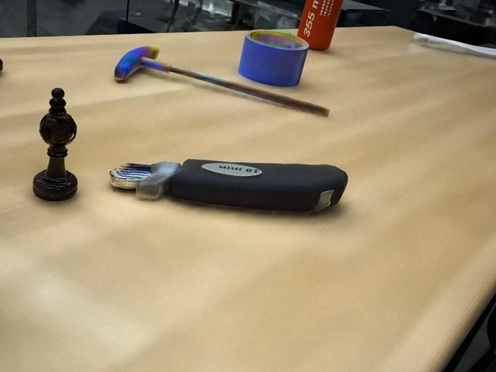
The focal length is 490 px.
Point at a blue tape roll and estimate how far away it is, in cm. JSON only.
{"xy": [266, 57], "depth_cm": 62.2}
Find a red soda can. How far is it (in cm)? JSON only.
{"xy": [323, 23], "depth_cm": 87.0}
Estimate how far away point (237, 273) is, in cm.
27.8
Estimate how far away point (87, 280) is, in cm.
25.1
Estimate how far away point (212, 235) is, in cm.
30.8
